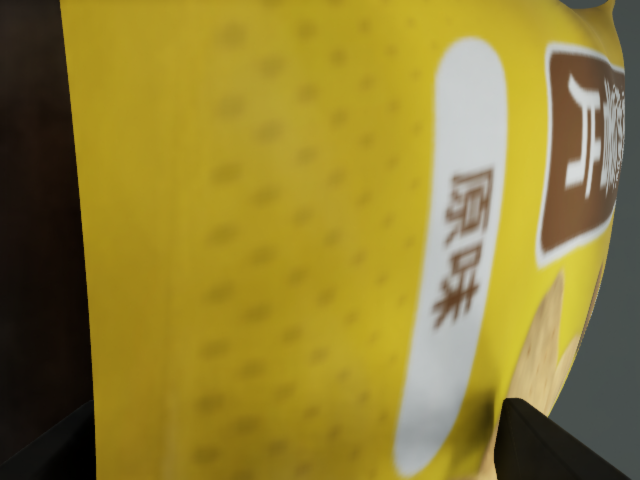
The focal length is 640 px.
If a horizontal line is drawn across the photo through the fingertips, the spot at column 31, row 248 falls above it.
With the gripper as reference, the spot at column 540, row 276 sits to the right.
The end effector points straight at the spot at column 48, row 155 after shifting 4 centimetres left and 4 centimetres up.
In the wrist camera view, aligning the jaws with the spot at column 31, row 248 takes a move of 4 centimetres left and 3 centimetres up.
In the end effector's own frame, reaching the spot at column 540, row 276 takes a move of 4 centimetres right, 2 centimetres up and 1 centimetre forward.
